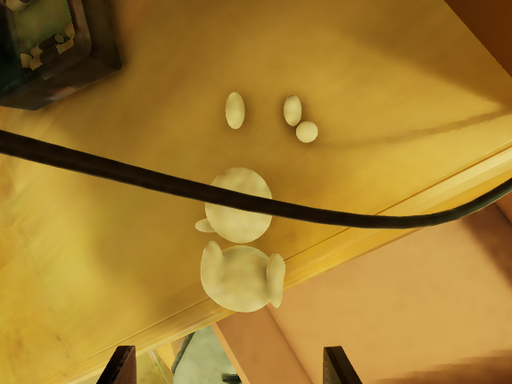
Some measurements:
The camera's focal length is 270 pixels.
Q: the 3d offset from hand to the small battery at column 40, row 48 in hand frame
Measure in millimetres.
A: 204 left, 191 up, 184 forward
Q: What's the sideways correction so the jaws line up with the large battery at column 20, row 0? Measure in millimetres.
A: 229 left
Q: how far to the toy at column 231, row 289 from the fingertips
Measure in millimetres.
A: 30
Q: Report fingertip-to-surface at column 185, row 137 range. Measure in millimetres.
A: 165
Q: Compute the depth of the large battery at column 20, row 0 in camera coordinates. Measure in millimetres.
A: 287
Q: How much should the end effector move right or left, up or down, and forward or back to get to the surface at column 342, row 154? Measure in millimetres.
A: 79 right, 83 up, 76 forward
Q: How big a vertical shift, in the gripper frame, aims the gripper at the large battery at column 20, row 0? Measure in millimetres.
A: 245 up
